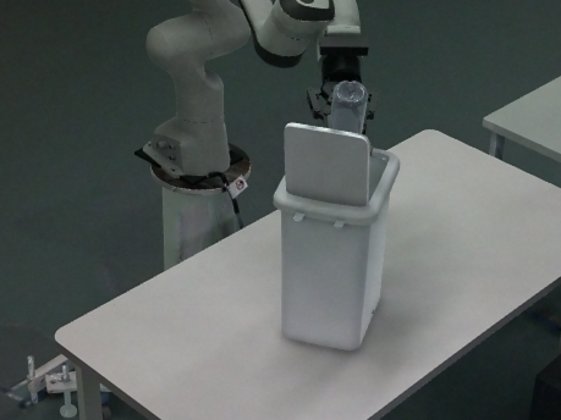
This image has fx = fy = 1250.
Q: I need to know: is the spot at (510, 305) over 580 centimetres from the camera? Yes or no?
A: No.
Q: Please tell me the depth of the white trash can at (340, 277) as seen from the camera. No need to be exact. Spell it out.
A: Two hundred thirty-three centimetres.
Q: farther from camera: the clear plastic bottle at (344, 112) or the spot at (554, 391)?
A: The spot at (554, 391).
Q: Is the spot at (50, 280) or the spot at (213, 281) the nearer one?
A: The spot at (213, 281).
Q: Next: the spot at (501, 257) or the spot at (44, 409), which is closer to the camera?
A: The spot at (501, 257).
Q: What depth would a depth sensor at the camera report for the spot at (304, 26)? No need to be exact. Spell it out.
A: Two hundred thirty-eight centimetres.
